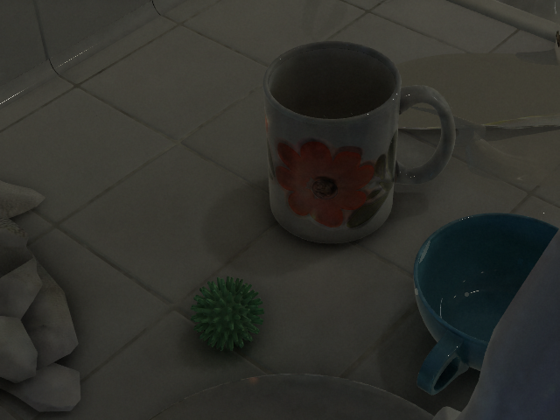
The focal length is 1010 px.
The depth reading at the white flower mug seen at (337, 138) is 580 mm.
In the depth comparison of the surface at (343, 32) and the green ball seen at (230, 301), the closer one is the green ball seen at (230, 301).
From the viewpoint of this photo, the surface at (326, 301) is 606 mm away.
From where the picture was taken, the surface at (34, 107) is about 760 mm away.
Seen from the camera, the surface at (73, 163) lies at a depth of 710 mm.
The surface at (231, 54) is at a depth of 803 mm.
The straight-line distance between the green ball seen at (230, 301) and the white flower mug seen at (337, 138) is 112 mm.
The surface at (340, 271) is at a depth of 624 mm.
